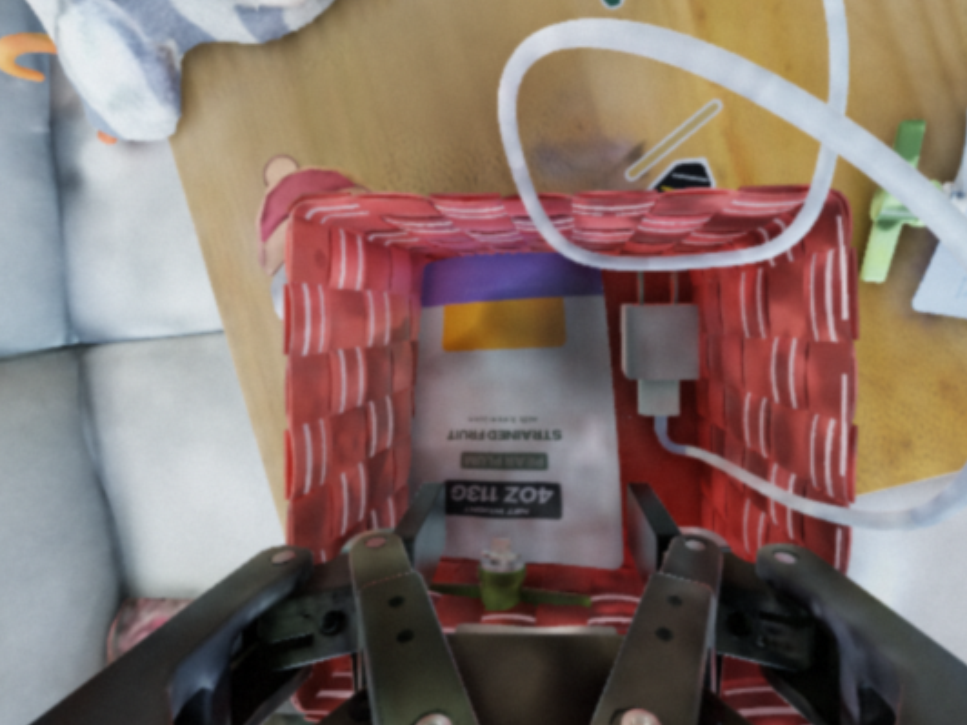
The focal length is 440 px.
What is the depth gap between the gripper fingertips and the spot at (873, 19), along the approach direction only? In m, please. 0.020
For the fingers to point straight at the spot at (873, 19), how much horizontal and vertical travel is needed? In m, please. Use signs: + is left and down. [-0.137, -0.187]
